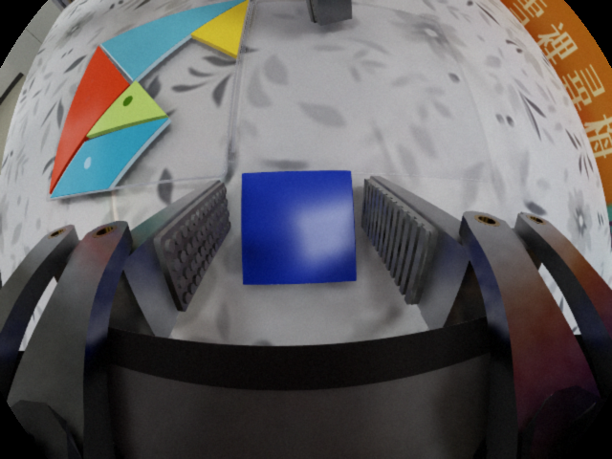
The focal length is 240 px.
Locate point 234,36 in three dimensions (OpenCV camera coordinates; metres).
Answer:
(-0.043, -0.116, 0.106)

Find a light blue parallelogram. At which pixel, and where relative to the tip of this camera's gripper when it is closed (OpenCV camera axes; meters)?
(101, 163), offset (-0.111, -0.025, -0.006)

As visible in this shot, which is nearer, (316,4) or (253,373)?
(253,373)

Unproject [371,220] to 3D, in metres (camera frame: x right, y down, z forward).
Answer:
(0.025, -0.003, 0.088)

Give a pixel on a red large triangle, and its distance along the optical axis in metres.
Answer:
(82, 115), 0.098 metres

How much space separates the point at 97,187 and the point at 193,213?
3.59 inches

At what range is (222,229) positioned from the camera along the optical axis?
9.1cm

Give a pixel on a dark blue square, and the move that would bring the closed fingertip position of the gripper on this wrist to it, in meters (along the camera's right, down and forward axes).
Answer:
[300, 207], offset (0.002, 0.002, -0.001)

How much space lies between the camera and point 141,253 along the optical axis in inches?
1.59

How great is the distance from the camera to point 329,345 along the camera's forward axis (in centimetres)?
2.1

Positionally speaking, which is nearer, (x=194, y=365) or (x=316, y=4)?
(x=194, y=365)

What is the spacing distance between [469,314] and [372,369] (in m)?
0.038

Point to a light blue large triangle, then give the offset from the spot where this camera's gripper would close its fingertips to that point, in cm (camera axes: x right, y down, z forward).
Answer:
[178, 27], offset (-8.4, -12.9, 0.4)

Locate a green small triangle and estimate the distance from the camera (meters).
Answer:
[116, 116], 0.099 meters

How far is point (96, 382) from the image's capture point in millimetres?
12

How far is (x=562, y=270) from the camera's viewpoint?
22mm

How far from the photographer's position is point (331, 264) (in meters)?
0.100

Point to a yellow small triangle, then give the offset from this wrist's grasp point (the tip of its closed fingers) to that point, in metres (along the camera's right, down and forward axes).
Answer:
(214, 32), offset (-0.053, -0.111, 0.004)

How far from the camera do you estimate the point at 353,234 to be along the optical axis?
10.1cm

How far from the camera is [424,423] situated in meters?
0.013

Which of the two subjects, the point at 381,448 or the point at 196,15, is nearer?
the point at 381,448
